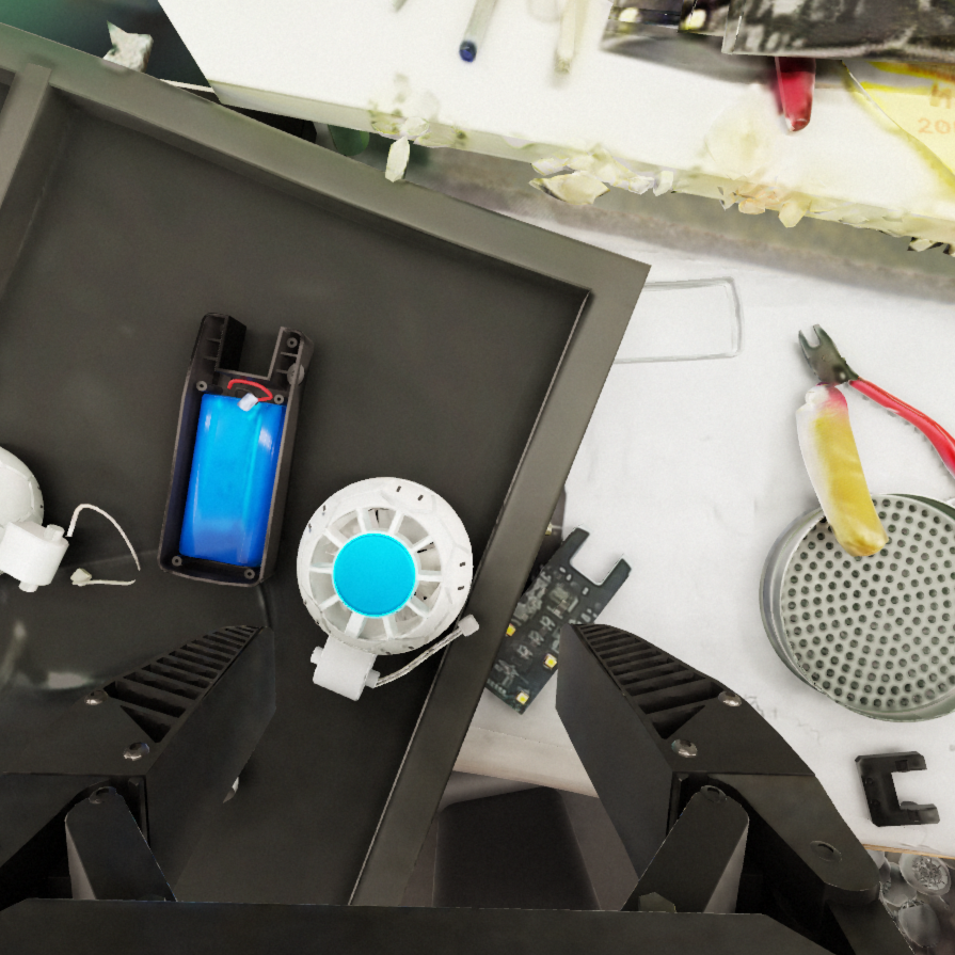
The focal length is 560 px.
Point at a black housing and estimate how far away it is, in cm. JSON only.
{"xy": [224, 543], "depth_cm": 23.0}
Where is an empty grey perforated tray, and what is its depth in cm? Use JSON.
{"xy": [950, 572], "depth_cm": 29.0}
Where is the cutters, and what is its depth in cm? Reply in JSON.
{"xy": [853, 528], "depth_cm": 26.5}
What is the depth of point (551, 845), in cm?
64.3
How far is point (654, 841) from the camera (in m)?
0.092
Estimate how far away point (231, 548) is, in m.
0.229
